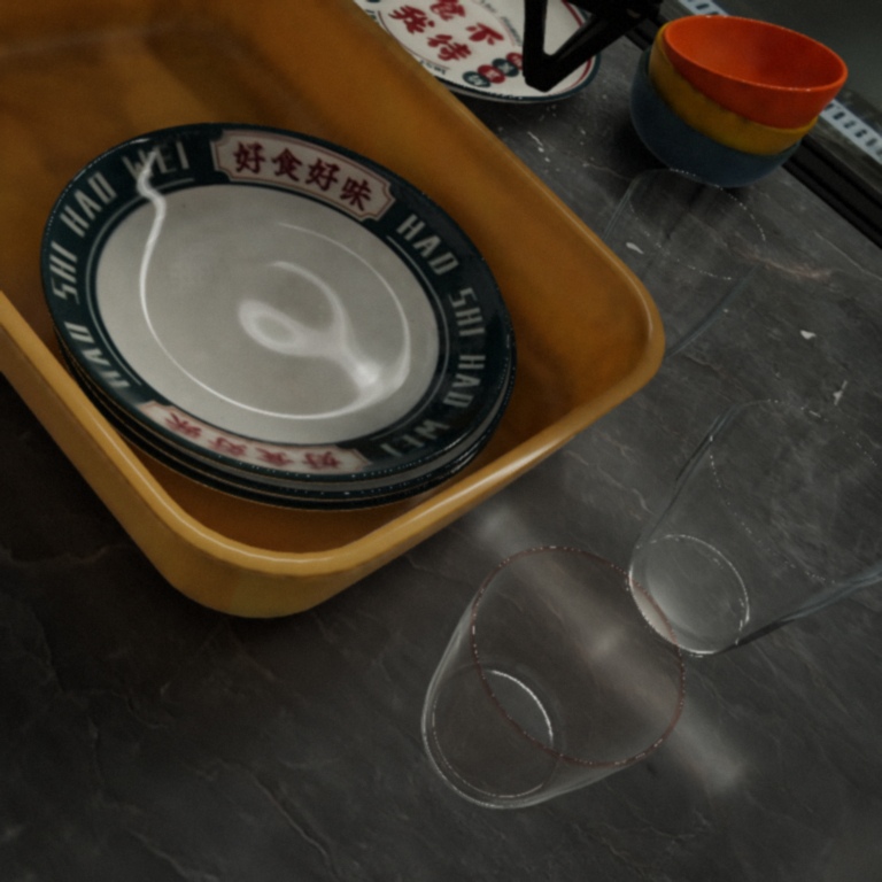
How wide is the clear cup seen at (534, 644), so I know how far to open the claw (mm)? 93
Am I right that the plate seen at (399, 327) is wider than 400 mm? No.
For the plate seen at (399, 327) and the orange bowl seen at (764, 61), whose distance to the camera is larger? orange bowl
